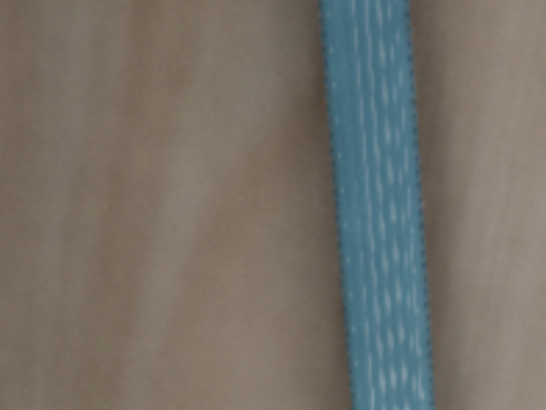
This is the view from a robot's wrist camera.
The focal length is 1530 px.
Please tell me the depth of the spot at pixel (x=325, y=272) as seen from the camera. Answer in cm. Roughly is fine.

Around 22 centimeters.

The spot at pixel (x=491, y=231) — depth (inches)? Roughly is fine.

It's about 8 inches away.

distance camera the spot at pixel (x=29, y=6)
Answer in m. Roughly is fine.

0.21 meters, roughly.

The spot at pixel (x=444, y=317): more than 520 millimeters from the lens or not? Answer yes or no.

No.

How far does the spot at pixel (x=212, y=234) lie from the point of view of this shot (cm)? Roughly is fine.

Its depth is about 22 centimeters.

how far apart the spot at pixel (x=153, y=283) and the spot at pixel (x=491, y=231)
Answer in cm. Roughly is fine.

Around 5 centimeters.

